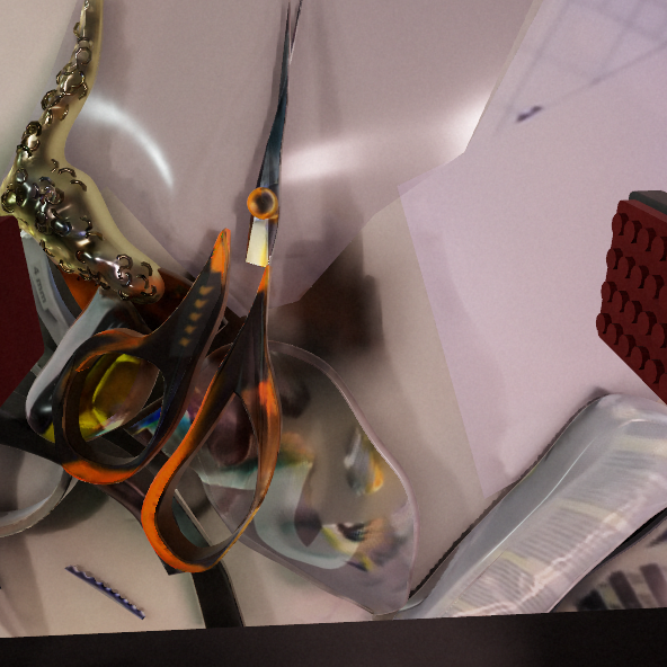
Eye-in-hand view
Query: The orange scissors at (236, 370) is it farther from camera than the tape roll at (6, 521)? (yes/no)
Result: No.
Query: Tell me which of the spot at pixel (510, 359) and the spot at pixel (202, 327) is more distant from the lens. Answer in a sentence.
Result: Of the pair the spot at pixel (510, 359) and the spot at pixel (202, 327), the one farther out is the spot at pixel (510, 359).
Query: How far away does the spot at pixel (346, 368) sit from the point where this was shot? Answer in a sentence.
Result: The spot at pixel (346, 368) lies at roughly 25.6 centimeters from the camera.
Query: quick check: the small serrated strip at (125, 604) or the spot at pixel (257, 485) closer to cam? Answer in a sentence.
Result: In this photo, of the small serrated strip at (125, 604) and the spot at pixel (257, 485), the one closer to the camera is the spot at pixel (257, 485).
Query: I'd like the distance from the camera to the spot at pixel (392, 566). Answer in a sentence.
Result: From the viewpoint of this photo, the spot at pixel (392, 566) is 25.1 centimeters away.
Query: depth of the spot at pixel (638, 408)
Answer in a sentence.
Result: The spot at pixel (638, 408) is at a depth of 23.5 centimeters.
